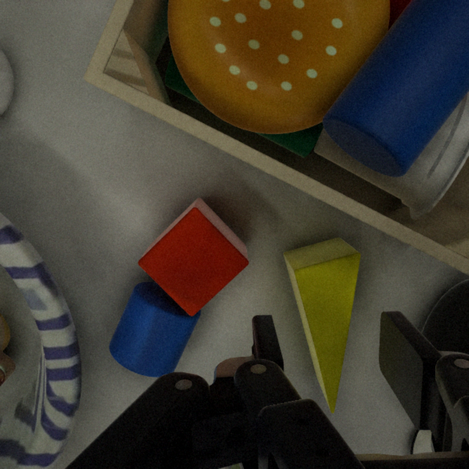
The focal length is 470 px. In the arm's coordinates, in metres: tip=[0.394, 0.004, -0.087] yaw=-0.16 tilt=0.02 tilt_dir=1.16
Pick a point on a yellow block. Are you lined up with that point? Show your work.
Yellow block: pixel (325, 292)
Where the gripper would land: (318, 324)
Offset right in the picture ≈ 0.002 m
Offset up in the picture ≈ 0.012 m
Picture right, in the arm's axes = (cos(yaw), sin(yaw)) = (cos(-0.16), sin(-0.16)) = (0.987, -0.159)
Picture up, in the arm's axes = (-sin(yaw), cos(yaw)) = (0.159, 0.987)
Move = offset right × picture right + offset up × picture up = 0.002 × (0.987, -0.159) + 0.012 × (0.159, 0.987) = (0.004, 0.012) m
Target = tip + move = (0.394, 0.004) + (0.004, 0.012) = (0.398, 0.016) m
Distance to move = √(0.004² + 0.012²) = 0.013 m
Lined up (within 0.02 m)? 0.013 < 0.02, so yes
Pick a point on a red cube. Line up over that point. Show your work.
Red cube: pixel (182, 263)
Where the gripper would land: (318, 324)
Offset right in the picture ≈ -0.050 m
Offset up in the picture ≈ 0.025 m
Picture right, in the arm's axes = (cos(yaw), sin(yaw)) = (cos(-0.16), sin(-0.16)) = (0.987, -0.159)
Picture up, in the arm's axes = (-sin(yaw), cos(yaw)) = (0.159, 0.987)
Move = offset right × picture right + offset up × picture up = -0.050 × (0.987, -0.159) + 0.025 × (0.159, 0.987) = (-0.045, 0.033) m
Target = tip + move = (0.394, 0.004) + (-0.045, 0.033) = (0.349, 0.037) m
Distance to move = √((-0.045)² + 0.033²) = 0.056 m
Lined up before moving (within 0.02 m)? 0.056 ≥ 0.02, so no
